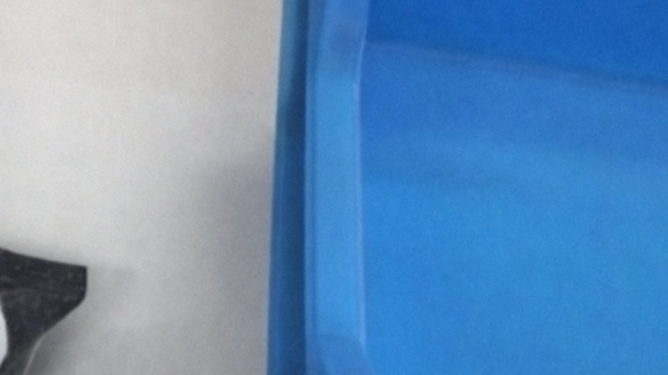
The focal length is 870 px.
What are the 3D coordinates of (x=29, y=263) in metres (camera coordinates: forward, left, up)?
(0.256, 0.093, -0.023)

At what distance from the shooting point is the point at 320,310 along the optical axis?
188mm

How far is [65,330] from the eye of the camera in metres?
0.27

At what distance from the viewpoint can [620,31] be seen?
31.5 cm

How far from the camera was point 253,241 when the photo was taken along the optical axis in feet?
0.99

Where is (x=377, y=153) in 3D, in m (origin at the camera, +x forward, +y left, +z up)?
(0.291, -0.013, 0.011)

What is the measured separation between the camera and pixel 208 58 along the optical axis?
1.079 feet

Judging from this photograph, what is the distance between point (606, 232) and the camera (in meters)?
0.31

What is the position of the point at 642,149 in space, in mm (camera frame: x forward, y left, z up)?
(326, -106, 13)

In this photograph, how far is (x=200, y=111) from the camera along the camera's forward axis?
318mm

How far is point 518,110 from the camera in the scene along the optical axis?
316 millimetres

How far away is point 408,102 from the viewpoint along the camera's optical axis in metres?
0.30

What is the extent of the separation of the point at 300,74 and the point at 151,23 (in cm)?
11.1
